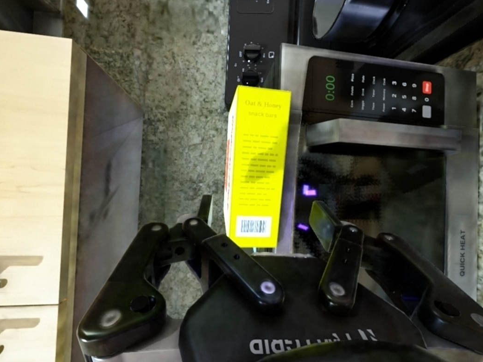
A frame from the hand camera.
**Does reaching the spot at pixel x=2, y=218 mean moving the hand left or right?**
The answer is left.

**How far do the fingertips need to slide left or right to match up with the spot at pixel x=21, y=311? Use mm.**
Approximately 340 millimetres left.

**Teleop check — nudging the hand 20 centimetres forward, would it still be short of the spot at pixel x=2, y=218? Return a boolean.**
False

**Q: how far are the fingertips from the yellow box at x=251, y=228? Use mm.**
The yellow box at x=251, y=228 is 43 millimetres away.

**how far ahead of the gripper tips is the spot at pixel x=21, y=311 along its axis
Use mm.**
Estimated 69 millimetres.

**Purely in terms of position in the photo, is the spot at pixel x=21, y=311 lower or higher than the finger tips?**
The spot at pixel x=21, y=311 is lower in the photo.

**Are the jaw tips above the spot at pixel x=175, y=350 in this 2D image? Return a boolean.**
True.

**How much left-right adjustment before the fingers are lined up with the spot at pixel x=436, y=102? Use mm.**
232 millimetres right, approximately.

